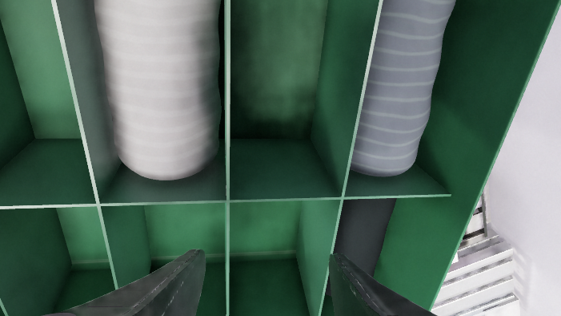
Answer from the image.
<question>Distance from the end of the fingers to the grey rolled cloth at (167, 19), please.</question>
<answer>Around 10.3 cm to the grey rolled cloth at (167, 19).</answer>
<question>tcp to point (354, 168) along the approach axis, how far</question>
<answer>Roughly 6.5 cm.</answer>
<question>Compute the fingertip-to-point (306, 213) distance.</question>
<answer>It's 11.5 cm.</answer>
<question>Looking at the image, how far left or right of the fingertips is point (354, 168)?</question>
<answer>Roughly 4.9 cm right for point (354, 168).</answer>
